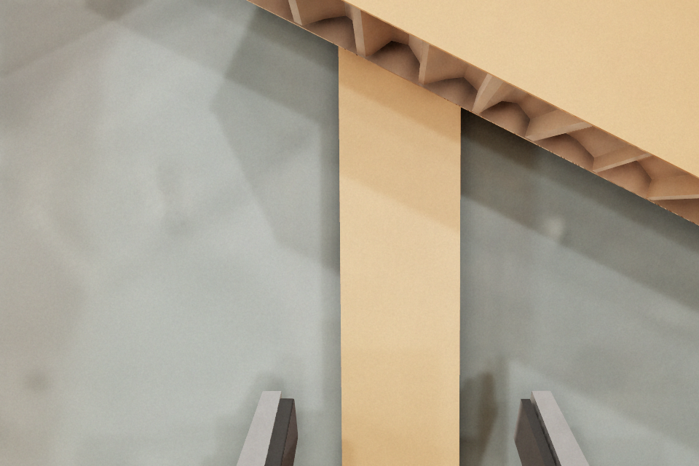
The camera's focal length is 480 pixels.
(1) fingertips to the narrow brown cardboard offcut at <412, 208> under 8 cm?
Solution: yes
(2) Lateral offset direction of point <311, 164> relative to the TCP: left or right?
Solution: left
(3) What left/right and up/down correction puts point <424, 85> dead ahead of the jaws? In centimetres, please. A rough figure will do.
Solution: right by 0 cm / up by 7 cm
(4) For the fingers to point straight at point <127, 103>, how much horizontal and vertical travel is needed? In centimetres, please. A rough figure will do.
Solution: left by 7 cm / up by 6 cm
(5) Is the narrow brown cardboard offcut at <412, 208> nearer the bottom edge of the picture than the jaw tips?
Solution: no
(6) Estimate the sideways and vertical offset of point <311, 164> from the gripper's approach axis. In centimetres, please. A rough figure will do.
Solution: left by 2 cm / up by 4 cm
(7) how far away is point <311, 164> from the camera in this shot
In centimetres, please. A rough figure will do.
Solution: approx. 13 cm
